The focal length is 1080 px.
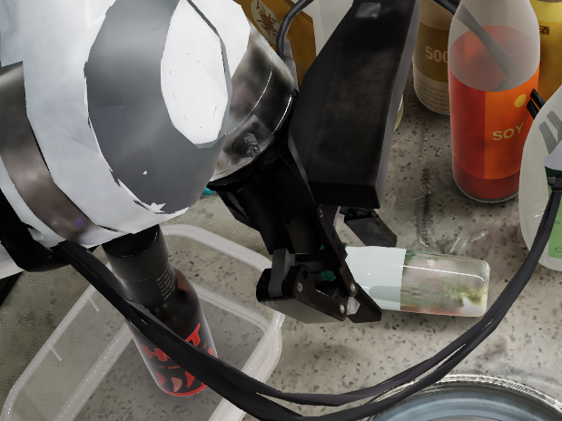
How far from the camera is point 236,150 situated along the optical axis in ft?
1.821

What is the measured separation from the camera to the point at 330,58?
22.55 inches

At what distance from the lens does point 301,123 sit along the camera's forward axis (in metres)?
0.556

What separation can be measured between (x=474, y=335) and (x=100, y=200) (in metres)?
0.225

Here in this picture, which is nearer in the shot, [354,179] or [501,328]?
[354,179]

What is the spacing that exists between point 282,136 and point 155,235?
0.091 m

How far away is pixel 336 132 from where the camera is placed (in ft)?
1.774

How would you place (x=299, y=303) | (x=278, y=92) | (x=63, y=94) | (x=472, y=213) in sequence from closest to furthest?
1. (x=63, y=94)
2. (x=278, y=92)
3. (x=299, y=303)
4. (x=472, y=213)

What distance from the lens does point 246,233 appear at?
31.20 inches

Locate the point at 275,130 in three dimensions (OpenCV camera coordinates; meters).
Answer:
(-0.003, -0.042, 0.565)

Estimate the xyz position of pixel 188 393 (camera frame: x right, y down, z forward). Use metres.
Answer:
(-0.061, 0.120, 0.711)

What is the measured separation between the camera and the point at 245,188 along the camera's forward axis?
59.2 centimetres

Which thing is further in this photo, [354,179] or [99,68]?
[354,179]

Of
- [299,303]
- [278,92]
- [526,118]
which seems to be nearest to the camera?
[278,92]

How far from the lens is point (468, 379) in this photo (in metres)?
0.675

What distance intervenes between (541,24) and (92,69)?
0.370 m

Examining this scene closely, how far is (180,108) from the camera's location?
446mm

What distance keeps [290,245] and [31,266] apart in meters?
0.194

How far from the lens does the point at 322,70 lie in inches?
22.48

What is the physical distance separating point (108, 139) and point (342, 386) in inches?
13.22

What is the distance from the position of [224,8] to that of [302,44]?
0.173 meters

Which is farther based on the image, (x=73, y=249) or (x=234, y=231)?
(x=234, y=231)

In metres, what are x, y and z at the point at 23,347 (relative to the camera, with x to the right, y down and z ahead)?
(-0.182, 0.096, 0.762)
